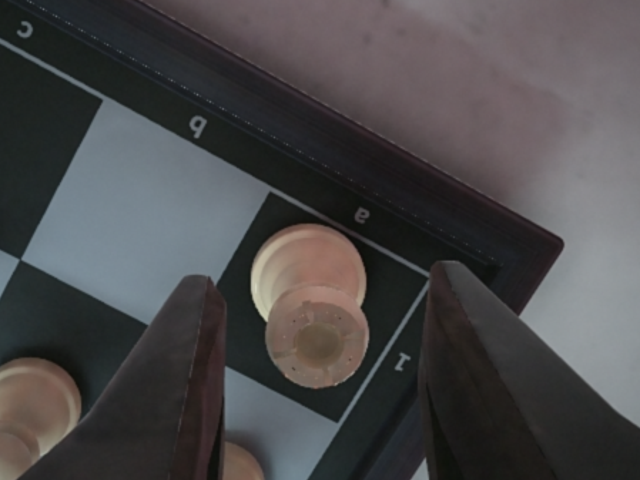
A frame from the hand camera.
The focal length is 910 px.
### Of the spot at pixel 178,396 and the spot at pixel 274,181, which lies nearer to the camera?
The spot at pixel 178,396

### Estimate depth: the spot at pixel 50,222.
Approximately 5.2 inches

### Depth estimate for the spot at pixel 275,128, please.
Approximately 5.0 inches

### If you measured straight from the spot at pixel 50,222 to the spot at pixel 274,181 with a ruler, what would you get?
Approximately 1.3 inches

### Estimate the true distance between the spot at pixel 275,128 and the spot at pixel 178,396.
Approximately 2.4 inches

